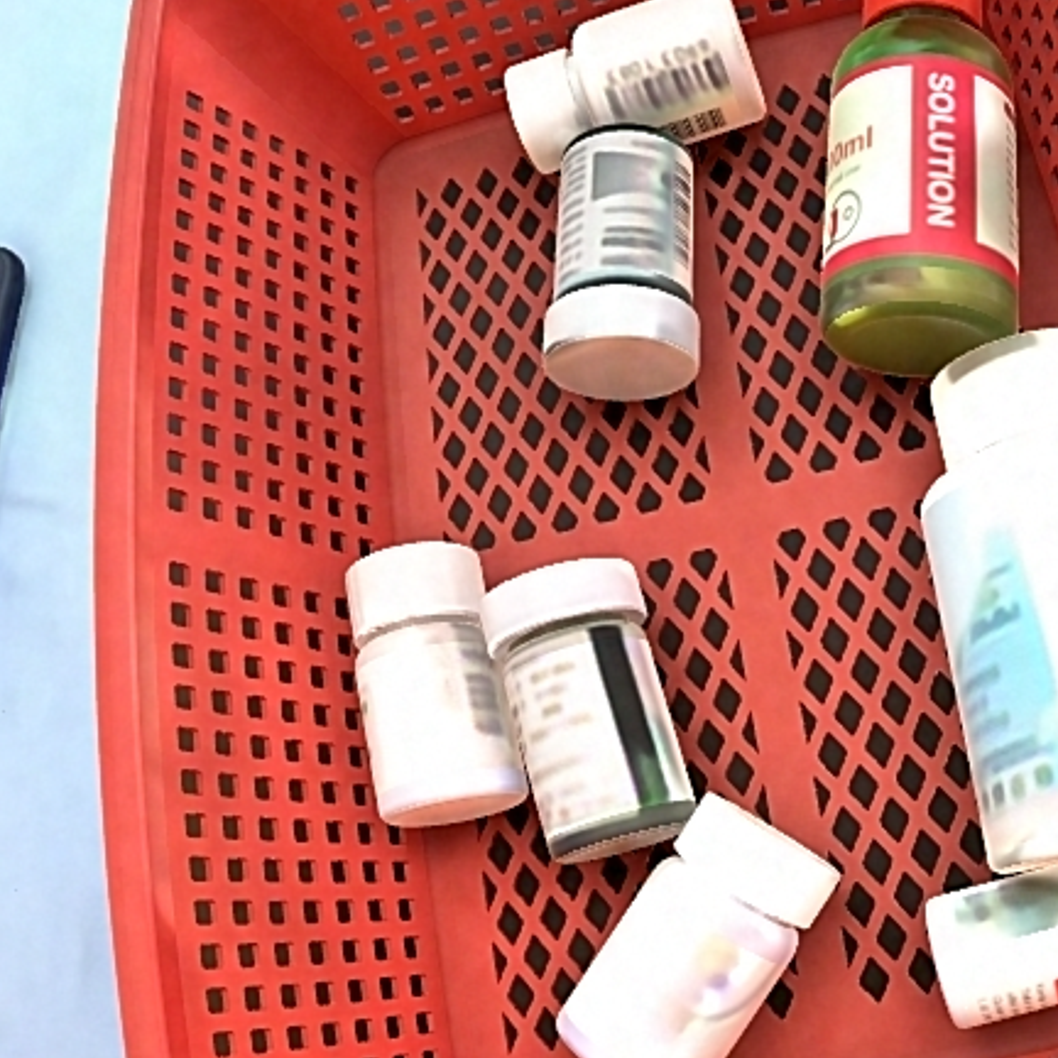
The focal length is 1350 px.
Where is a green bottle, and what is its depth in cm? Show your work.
Position in the image: (897, 243)
Endpoints: (828, 165), (1016, 165)
Apparent size = 1016 - 828 = 188 px
Physical size ≈ 3.9 cm
Depth = focal length × physical size / apparent size = 1350 × 3.9 / 188 = 28.0 cm
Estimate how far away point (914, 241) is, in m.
0.258
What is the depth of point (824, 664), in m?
0.274
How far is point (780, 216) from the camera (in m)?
0.319
